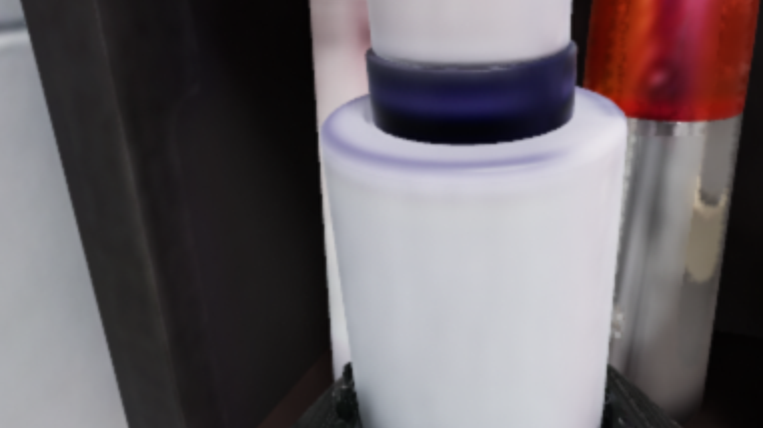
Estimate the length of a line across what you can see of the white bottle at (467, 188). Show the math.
Real size ≈ 3.2 cm
Edges: (326, 188), (622, 188)
Size in pixels = 622 - 326 = 296 px
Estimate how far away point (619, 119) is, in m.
0.07
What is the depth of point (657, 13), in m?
0.12
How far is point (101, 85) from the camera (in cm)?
10.3
